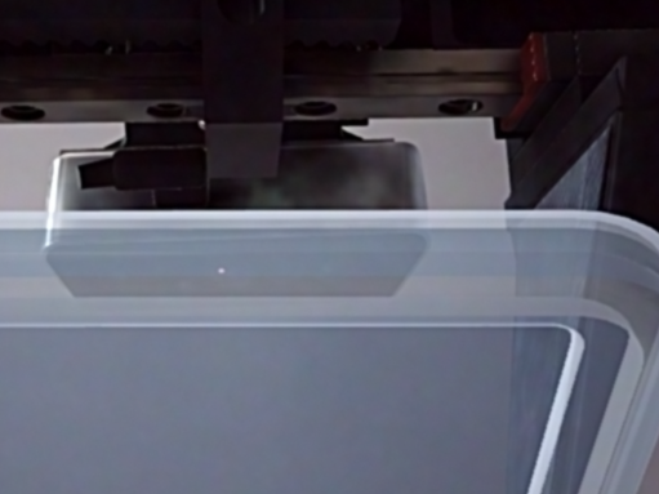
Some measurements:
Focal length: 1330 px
Input: Checking: how far is pixel (40, 22) from pixel (23, 26)? [mm]
Output: roughly 3 millimetres
Input: Checking: how far is pixel (29, 190) from pixel (61, 84)? [mm]
Output: I'd say 832 millimetres.
Input: Can you tell how far pixel (40, 22) is from the camera? [mm]
Output: That's 165 millimetres.
Input: What's the camera depth reading for pixel (23, 26)? [mm]
Output: Looks like 166 millimetres.
Input: So how far away from us is pixel (218, 160) in this picture? [mm]
Output: It's 183 millimetres away.
Input: How big is the depth gap between pixel (29, 190) and pixel (508, 74)? [mm]
Output: Just about 804 millimetres.
